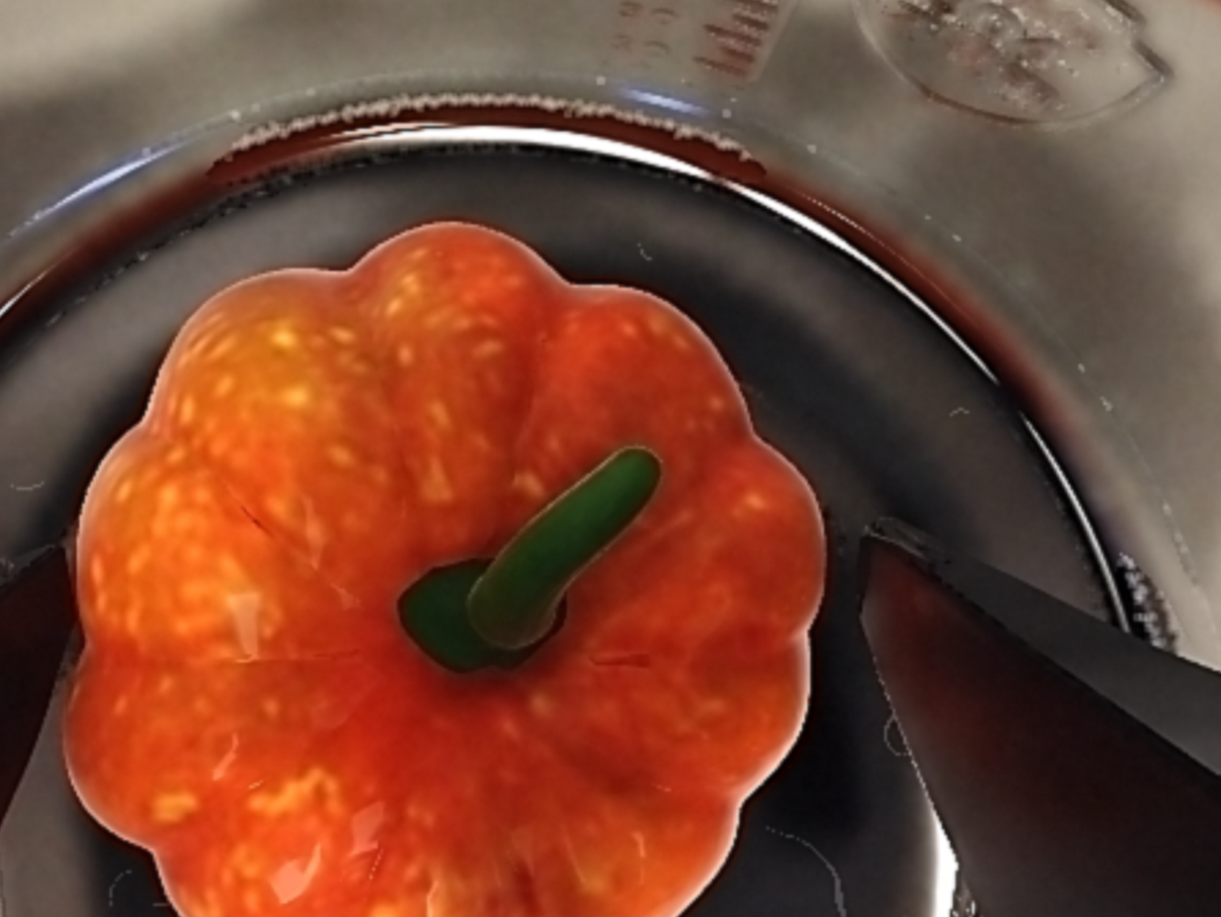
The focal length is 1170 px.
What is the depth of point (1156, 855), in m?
0.080
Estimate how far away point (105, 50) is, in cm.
12.7
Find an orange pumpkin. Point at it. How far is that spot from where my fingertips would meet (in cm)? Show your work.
Where the fingertips would meet: pixel (472, 584), depth ~ 13.0 cm
Orange pumpkin: pixel (433, 666), depth ~ 10.9 cm
Ahead = object depth - fingertip depth = 10.9 - 13.0 = -2.1 cm
Right of the fingertips ~ -0.2 cm
Down from the fingertips ~ 0.5 cm
Straight-line distance = sqrt(ahead**2 + right**2 + down**2) = sqrt((-2.1)**2 + (-0.2)**2 + 0.5**2) = 2.2 cm
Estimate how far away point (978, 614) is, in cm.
10.2
